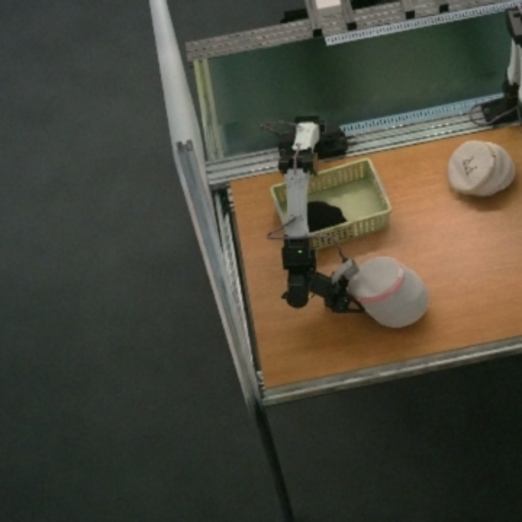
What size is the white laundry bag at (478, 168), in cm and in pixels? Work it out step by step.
Actual size ≈ 18.9 cm
Edges: (446, 168), (514, 168)
Size in pixels = 514 − 446 = 68 px
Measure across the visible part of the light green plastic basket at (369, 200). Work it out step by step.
Actual size ≈ 21.3 cm
Edges: (335, 167), (356, 237)
Size in pixels = √((356 − 335)² + (237 − 167)²) = 73 px
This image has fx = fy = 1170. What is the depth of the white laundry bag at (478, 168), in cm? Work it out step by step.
Depth = focal length × actual size ÷ size in pixels = 1170 × 18.9 ÷ 68 = 325.2 cm
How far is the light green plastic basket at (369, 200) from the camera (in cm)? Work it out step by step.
Depth = focal length × actual size ÷ size in pixels = 1170 × 21.3 ÷ 73 = 341.4 cm
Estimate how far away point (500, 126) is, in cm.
344.1
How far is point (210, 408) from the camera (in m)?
3.84
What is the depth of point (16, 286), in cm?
420.4
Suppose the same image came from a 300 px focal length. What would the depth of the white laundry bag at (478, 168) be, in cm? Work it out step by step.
Depth = focal length × actual size ÷ size in pixels = 300 × 18.9 ÷ 68 = 83.4 cm
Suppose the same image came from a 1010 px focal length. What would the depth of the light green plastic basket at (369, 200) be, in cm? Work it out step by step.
Depth = focal length × actual size ÷ size in pixels = 1010 × 21.3 ÷ 73 = 294.7 cm
